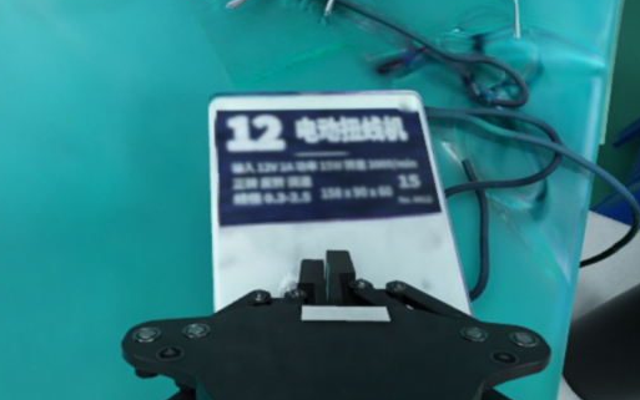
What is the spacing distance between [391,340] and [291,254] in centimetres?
8.7

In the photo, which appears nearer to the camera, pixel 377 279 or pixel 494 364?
pixel 494 364

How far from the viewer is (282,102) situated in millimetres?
235

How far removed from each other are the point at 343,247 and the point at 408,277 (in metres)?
0.025

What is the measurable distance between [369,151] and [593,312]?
2.027ft

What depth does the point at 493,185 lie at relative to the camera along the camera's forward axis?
0.963ft

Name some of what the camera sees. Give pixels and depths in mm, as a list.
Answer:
- black cable (484, 257): 282 mm

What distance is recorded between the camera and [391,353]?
0.118 metres

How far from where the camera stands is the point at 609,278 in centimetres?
84.4

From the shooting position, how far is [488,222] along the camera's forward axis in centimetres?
29.4

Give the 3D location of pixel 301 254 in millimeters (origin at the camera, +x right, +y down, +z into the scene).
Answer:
(-7, 20, 206)

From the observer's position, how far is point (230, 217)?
0.209 m

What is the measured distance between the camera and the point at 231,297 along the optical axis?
0.195 metres

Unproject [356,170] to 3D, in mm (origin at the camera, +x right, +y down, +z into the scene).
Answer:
(14, -12, 225)

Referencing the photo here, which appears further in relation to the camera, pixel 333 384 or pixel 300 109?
pixel 300 109

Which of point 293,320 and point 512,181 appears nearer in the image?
point 293,320

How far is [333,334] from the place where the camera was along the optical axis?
0.409 ft
